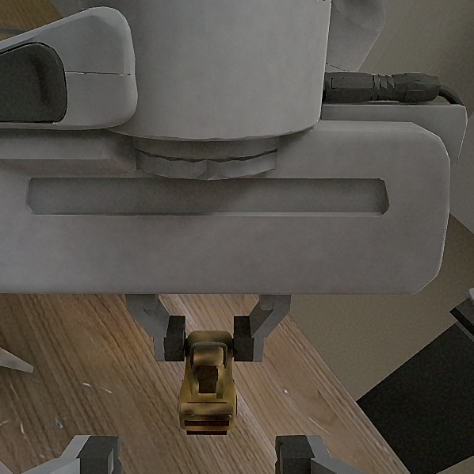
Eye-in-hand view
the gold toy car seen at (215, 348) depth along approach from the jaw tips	59 mm
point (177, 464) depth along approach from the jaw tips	177 mm
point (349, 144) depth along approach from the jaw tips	15 mm
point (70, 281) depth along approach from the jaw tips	40 mm
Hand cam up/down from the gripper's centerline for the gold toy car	up
